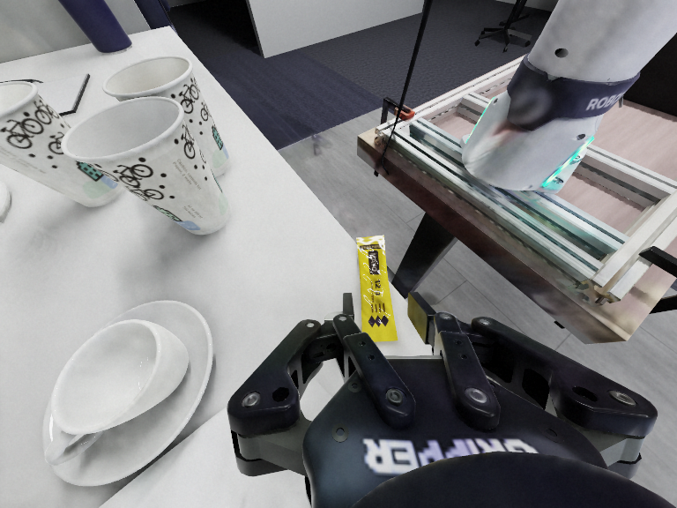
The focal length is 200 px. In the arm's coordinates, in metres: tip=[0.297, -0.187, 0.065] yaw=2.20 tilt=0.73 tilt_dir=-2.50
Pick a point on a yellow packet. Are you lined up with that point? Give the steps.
Yellow packet: at (380, 299)
Going straight down, the gripper lands at: (375, 310)
Error right in the picture ~ 0.005 m
Error up in the picture ~ 0.010 m
Picture right, in the arm's axes = (cos(yaw), sin(yaw)) = (cos(2.20), sin(2.20)) = (-0.589, 0.808)
Picture up, in the arm's axes = (-sin(yaw), cos(yaw)) = (-0.808, -0.589)
Move = error right * picture right + error up * picture up = 0.005 * (-0.589, 0.808) + 0.010 * (-0.808, -0.589) = (-0.011, -0.002) m
Target = tip + move = (0.297, -0.187) + (-0.011, -0.002) = (0.286, -0.189) m
Distance to move = sqrt((-0.011)**2 + (-0.002)**2) = 0.011 m
Lined up (within 0.02 m)? 0.011 < 0.02, so yes
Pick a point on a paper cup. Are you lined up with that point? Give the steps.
Paper cup: at (140, 160)
Going straight down, the gripper lands at: (375, 310)
Error right in the picture ~ -0.182 m
Error up in the picture ~ 0.092 m
Picture right, in the arm's axes = (cos(yaw), sin(yaw)) = (cos(2.20), sin(2.20)) = (-0.589, 0.808)
Picture up, in the arm's axes = (-sin(yaw), cos(yaw)) = (-0.808, -0.589)
Move = error right * picture right + error up * picture up = -0.182 * (-0.589, 0.808) + 0.092 * (-0.808, -0.589) = (0.033, -0.201) m
Target = tip + move = (0.297, -0.187) + (0.033, -0.201) = (0.330, -0.388) m
Distance to move = sqrt(0.033**2 + (-0.201)**2) = 0.204 m
Lined up (within 0.02 m)? 0.204 >= 0.02, so no
